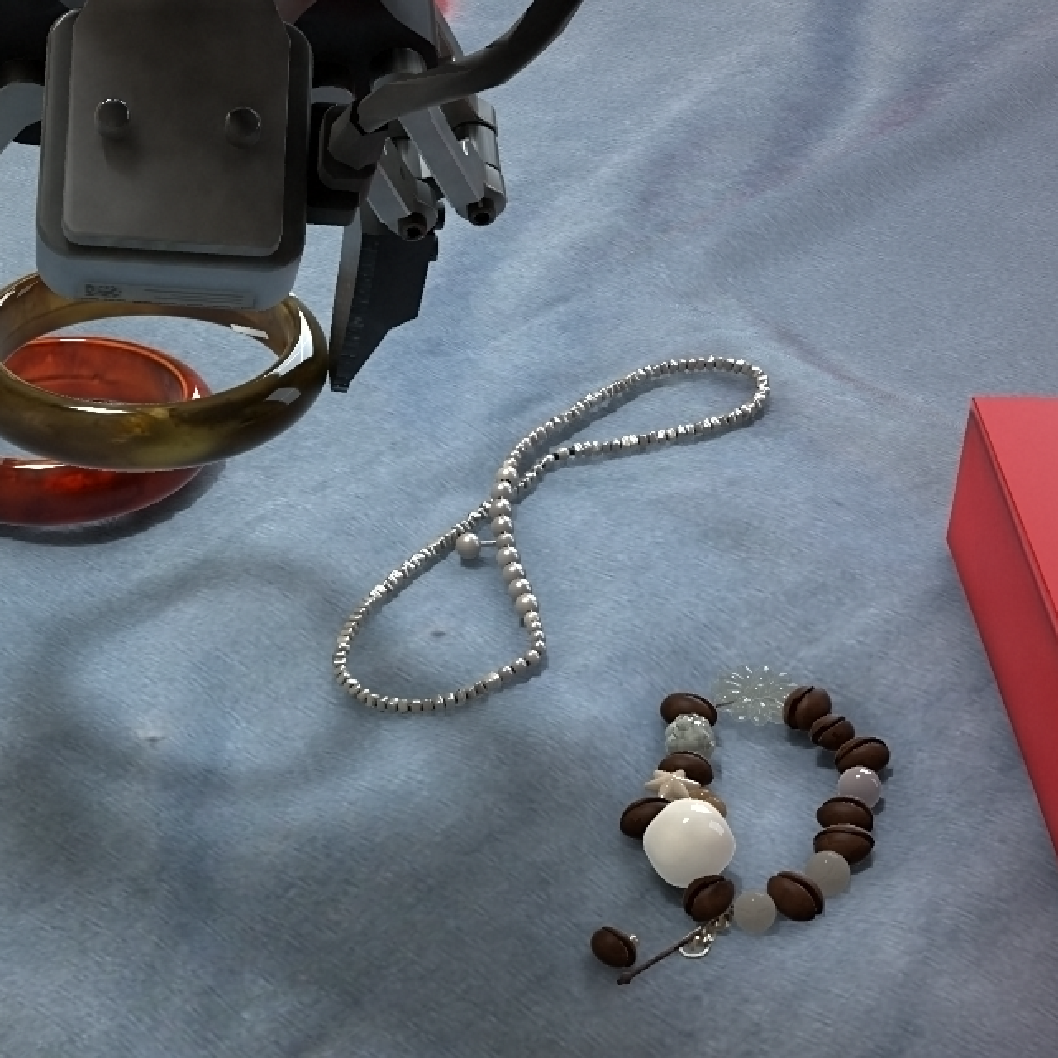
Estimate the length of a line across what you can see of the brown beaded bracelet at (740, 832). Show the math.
True size ≈ 4.9 cm
Edge pixels: (623, 811), (866, 856)
Size in pixels = √((866 - 623)² + (856 - 811)²) = 247 px
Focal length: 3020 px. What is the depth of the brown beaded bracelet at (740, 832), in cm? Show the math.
Depth = focal length · true size / size in pixels = 3020 · 4.9 / 247 = 59.9 cm
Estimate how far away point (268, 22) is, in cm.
47.3
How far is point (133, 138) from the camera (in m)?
0.47
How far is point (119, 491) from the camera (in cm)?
69.4
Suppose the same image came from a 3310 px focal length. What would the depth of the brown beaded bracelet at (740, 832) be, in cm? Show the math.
Depth = focal length · true size / size in pixels = 3310 · 4.9 / 247 = 65.7 cm
